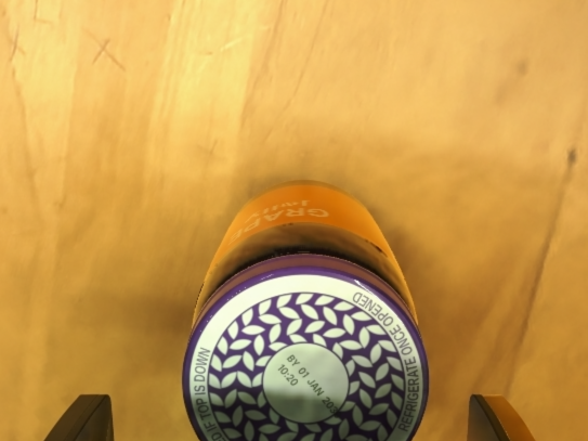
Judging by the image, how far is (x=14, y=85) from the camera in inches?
10.87

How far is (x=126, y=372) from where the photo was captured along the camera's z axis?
12.02 inches

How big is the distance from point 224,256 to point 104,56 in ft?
0.43

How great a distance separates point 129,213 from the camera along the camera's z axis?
0.29m

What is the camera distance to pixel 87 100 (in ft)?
0.91

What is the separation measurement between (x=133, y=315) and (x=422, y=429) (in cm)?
15.5

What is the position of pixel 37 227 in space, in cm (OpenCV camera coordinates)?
(-12.1, 0.3, 29.0)

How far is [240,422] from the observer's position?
0.17 meters

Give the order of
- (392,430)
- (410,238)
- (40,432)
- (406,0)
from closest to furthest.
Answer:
(392,430) < (406,0) < (410,238) < (40,432)

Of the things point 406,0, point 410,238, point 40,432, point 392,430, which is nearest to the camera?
point 392,430

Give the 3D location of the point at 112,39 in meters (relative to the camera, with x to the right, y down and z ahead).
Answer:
(-0.081, -0.080, 0.271)

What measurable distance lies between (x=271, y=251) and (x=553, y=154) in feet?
0.56

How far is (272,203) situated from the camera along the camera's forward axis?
229mm

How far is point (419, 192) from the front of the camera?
28.5 centimetres

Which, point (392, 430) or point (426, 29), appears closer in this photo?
point (392, 430)

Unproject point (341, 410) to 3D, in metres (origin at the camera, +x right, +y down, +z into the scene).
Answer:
(0.013, 0.051, 0.165)

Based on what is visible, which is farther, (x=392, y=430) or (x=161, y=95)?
(x=161, y=95)

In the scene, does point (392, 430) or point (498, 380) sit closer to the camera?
point (392, 430)

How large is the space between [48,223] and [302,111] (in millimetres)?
130

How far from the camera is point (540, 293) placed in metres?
0.29

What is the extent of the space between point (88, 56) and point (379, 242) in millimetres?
160

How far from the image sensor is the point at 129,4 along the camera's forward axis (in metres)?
0.27

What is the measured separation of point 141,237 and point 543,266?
0.19 meters
